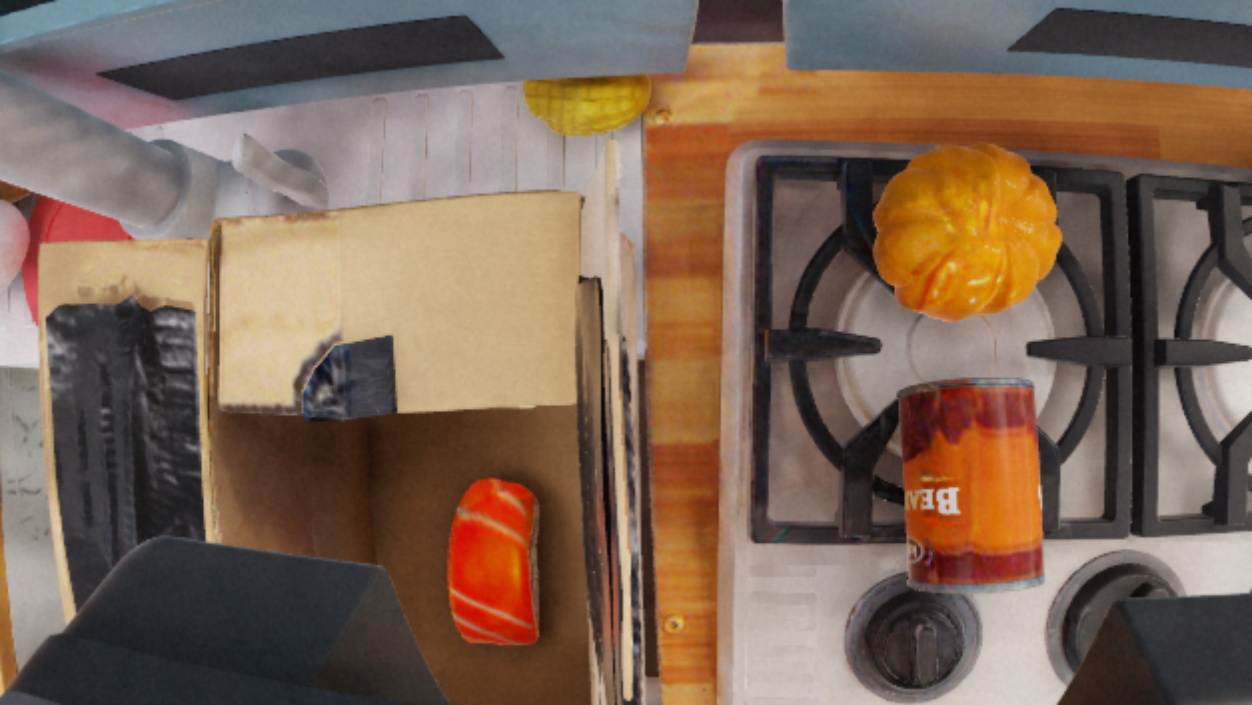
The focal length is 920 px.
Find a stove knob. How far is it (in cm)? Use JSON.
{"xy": [911, 642], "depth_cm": 30.2}
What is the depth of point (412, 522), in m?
0.328
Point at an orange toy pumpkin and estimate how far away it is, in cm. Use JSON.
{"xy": [981, 194], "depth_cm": 27.1}
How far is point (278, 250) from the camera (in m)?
0.220
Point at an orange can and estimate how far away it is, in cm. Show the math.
Pixel: (985, 434)
Endpoints: (965, 377), (977, 593)
Size in pixels = sqrt((977 - 965)^2 + (593 - 377)^2) = 216 px
True size: about 6.4 cm
Depth = focal length * true size / size in pixels = 920 * 6.4 / 216 = 27.3 cm
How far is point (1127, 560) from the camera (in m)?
0.320
